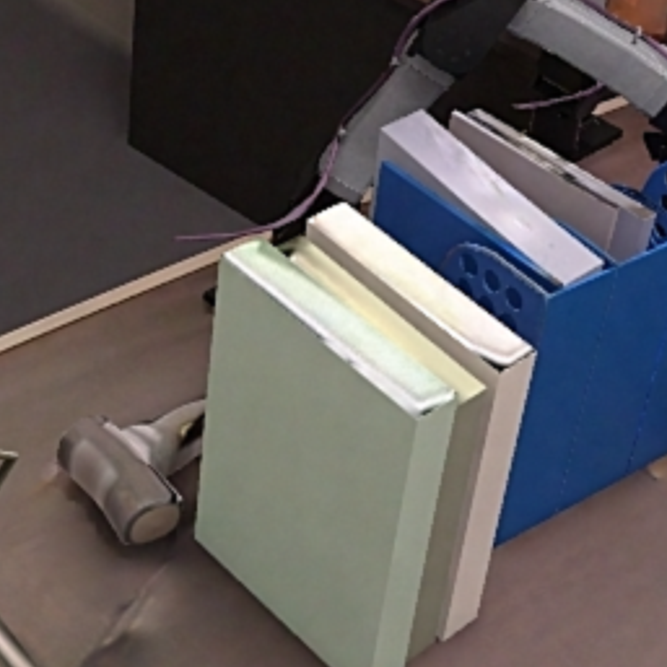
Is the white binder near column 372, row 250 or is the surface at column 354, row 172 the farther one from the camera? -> the surface at column 354, row 172
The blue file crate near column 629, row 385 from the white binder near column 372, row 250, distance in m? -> 0.33 m
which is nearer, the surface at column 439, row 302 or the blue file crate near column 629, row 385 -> the surface at column 439, row 302
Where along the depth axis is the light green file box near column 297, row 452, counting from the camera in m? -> 1.50 m
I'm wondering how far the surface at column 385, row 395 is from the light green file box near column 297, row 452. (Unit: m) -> 0.15 m
